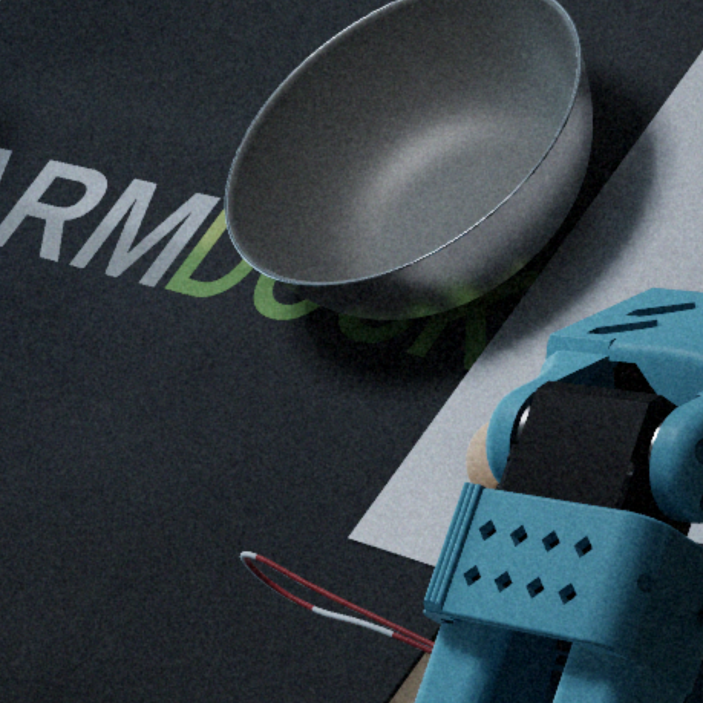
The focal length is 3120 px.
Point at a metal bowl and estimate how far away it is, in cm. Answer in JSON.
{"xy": [357, 161], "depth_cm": 99.6}
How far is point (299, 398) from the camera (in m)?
0.959
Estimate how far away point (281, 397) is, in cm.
96.4
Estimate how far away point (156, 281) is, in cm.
103.5
